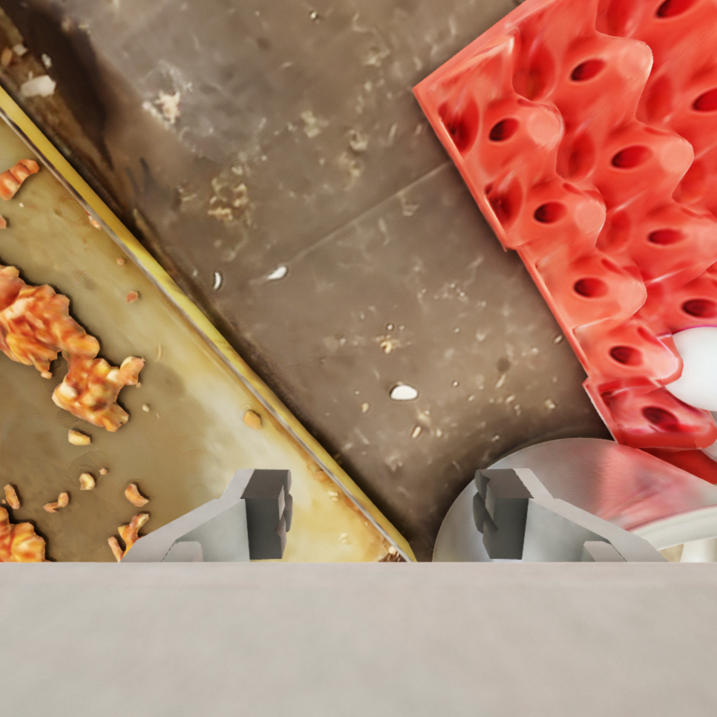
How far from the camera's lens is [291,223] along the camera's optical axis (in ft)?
0.764

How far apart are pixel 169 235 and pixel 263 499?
19.1cm

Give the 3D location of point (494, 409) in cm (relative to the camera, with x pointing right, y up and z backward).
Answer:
(9.0, -3.4, -26.3)

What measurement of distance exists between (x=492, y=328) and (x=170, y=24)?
0.798 feet

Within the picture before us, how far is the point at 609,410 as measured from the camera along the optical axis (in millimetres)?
258

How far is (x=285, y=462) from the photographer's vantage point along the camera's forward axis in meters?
0.269

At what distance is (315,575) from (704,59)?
277 mm

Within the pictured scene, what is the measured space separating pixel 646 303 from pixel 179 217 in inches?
11.12

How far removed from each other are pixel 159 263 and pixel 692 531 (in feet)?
0.927

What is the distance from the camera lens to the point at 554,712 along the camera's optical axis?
0.044 metres

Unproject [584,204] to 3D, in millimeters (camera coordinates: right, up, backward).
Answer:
(107, 73, -188)

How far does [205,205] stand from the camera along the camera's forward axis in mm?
230

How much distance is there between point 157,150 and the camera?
22.4cm

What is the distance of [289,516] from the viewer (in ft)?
0.375

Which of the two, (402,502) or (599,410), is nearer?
(599,410)

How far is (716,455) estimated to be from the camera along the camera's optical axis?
0.737 feet

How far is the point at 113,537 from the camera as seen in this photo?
0.278 meters

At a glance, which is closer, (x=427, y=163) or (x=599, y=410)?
(x=427, y=163)

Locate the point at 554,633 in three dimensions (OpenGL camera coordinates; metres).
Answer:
(0.026, -0.036, -0.053)

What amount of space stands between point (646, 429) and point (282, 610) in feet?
0.845
